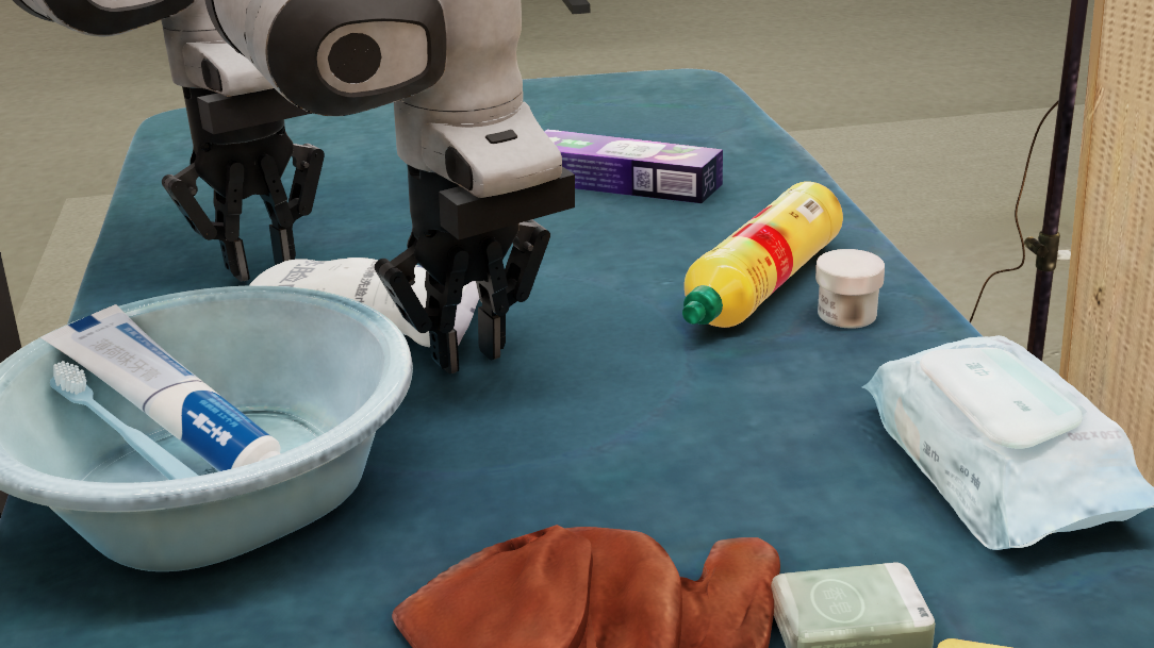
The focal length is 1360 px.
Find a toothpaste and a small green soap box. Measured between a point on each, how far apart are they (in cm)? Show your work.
Toothpaste: at (93, 344), depth ≈ 89.1 cm
Small green soap box: at (891, 624), depth ≈ 71.7 cm
Gap across the image ≈ 51.5 cm
Depth gap = 89.1 - 71.7 = 17.4 cm
Total distance = √(gap across the image² + depth gap²) = √(51.5² + 17.4²) = 54.4 cm
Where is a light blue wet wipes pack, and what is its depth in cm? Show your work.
Location: (978, 419)
Edge pixels: (935, 347), (1086, 527)
Size in the image = √((1086 - 935)² + (527 - 347)²) = 235 px
Real size ≈ 15.2 cm
Depth = focal length · real size / size in the image = 1360 · 15.2 / 235 = 88.0 cm
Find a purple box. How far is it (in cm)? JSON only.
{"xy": [617, 170], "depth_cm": 133.2}
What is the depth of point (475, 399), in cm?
97.9
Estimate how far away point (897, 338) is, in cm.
106.1
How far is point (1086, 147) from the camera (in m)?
2.167
